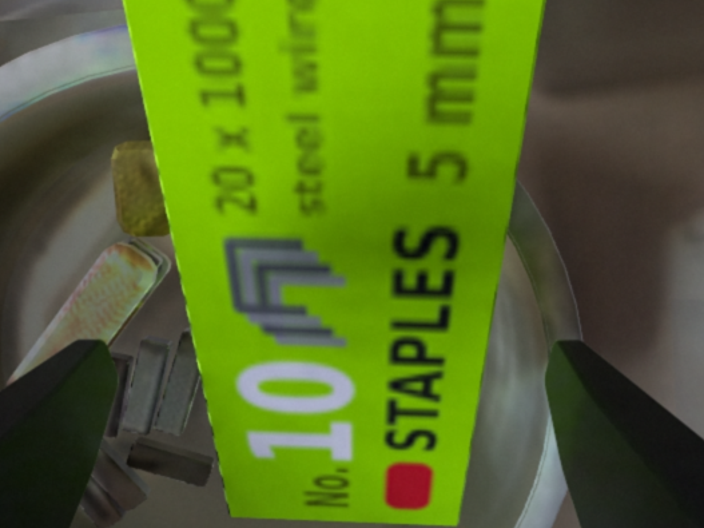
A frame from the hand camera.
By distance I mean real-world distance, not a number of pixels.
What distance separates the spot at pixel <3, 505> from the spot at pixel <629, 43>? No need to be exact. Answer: 20 cm
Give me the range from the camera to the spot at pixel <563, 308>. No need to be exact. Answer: 14 cm
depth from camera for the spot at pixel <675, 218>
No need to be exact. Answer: 18 cm
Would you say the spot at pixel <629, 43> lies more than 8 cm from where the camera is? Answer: yes
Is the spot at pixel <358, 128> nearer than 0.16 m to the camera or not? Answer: yes
